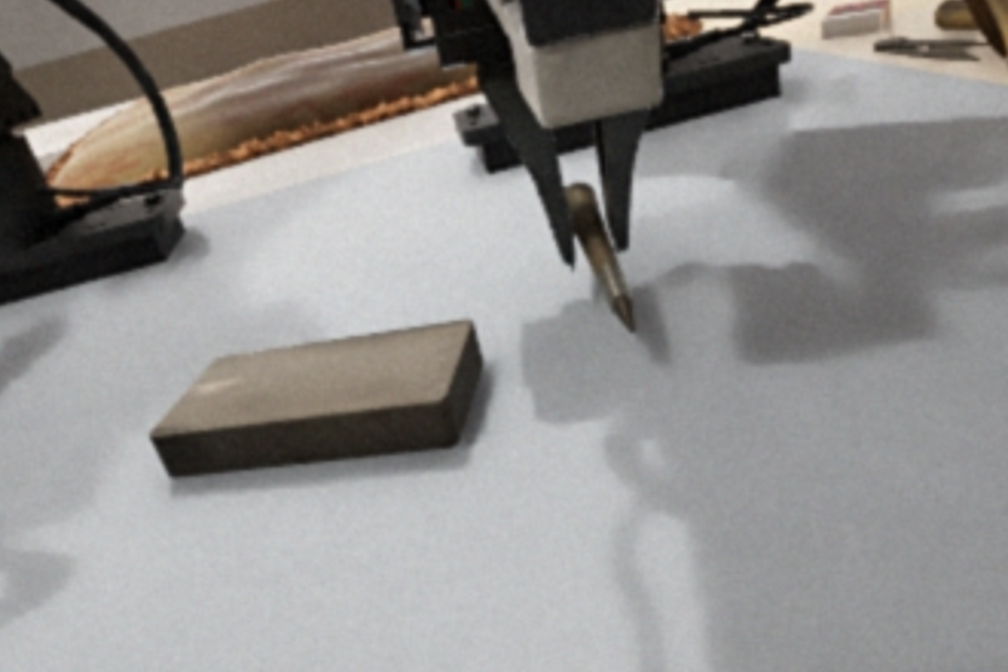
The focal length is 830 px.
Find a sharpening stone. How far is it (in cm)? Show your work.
Position in the image: (294, 392)
Edge pixels: (156, 426), (478, 380)
Size in pixels = sqrt((478 - 156)^2 + (426 - 380)^2) = 325 px
Real size: about 10.3 cm
Depth = focal length * real size / size in pixels = 830 * 10.3 / 325 = 26.3 cm
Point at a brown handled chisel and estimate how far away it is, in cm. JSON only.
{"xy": [597, 252], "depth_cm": 28.2}
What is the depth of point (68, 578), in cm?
23.2
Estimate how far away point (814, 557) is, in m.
0.17
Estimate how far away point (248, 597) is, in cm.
20.6
